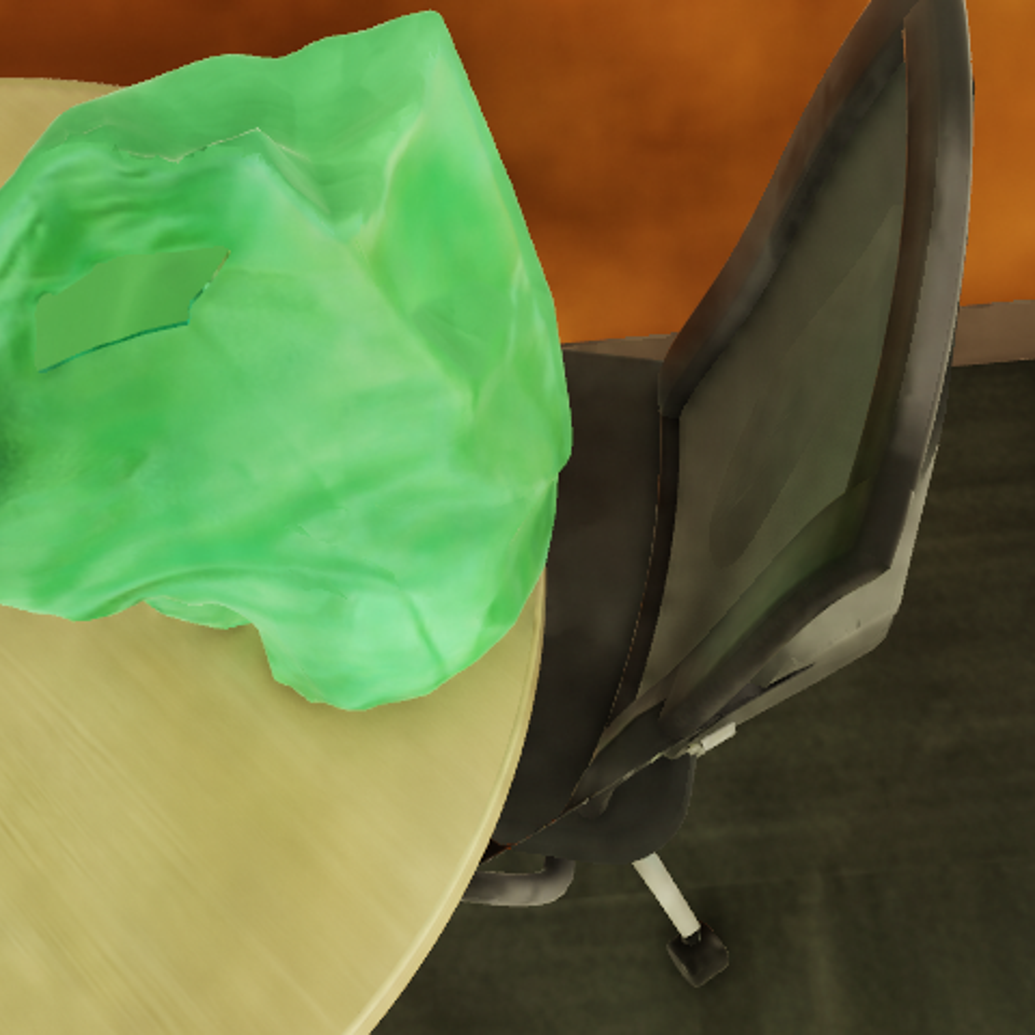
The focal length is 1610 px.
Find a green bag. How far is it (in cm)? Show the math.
Location: (143, 384)
Edges: (184, 620), (346, 34)
Size in the image = √((346 - 184)² + (620 - 34)²) = 608 px
Real size ≈ 33.7 cm
Depth = focal length × real size / size in the image = 1610 × 33.7 / 608 = 89.2 cm
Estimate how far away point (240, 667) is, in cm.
98.5
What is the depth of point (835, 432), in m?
0.920
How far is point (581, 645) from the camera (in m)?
1.256
